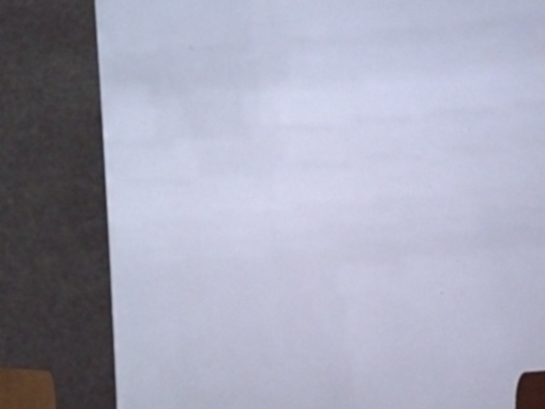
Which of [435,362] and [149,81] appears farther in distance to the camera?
[149,81]

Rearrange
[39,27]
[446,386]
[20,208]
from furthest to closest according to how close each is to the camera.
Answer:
1. [39,27]
2. [20,208]
3. [446,386]

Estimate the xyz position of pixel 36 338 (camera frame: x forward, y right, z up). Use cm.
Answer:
(98.5, -32.6, -18.5)

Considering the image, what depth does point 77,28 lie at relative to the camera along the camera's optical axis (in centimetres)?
113.4

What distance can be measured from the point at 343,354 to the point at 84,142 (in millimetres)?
799

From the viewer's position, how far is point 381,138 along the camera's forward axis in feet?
1.311

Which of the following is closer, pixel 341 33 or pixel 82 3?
pixel 341 33

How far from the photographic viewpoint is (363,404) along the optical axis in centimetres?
35.6

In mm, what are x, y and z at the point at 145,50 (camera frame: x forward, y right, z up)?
(412, -73, 88)

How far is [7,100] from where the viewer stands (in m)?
1.093

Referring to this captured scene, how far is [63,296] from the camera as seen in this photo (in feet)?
3.295

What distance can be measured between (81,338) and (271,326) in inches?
27.00

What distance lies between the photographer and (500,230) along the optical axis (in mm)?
386

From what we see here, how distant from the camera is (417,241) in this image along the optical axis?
382 mm

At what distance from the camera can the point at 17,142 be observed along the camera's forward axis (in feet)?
3.519

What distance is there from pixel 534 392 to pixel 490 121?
33.6 centimetres

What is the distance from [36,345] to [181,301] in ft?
2.263

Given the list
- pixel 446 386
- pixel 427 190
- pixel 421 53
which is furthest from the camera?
pixel 421 53

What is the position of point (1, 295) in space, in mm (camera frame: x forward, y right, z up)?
(1002, -381, -128)

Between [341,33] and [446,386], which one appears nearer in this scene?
[446,386]

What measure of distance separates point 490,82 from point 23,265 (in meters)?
0.785

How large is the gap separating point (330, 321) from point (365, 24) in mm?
174

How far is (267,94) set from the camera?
0.406 m
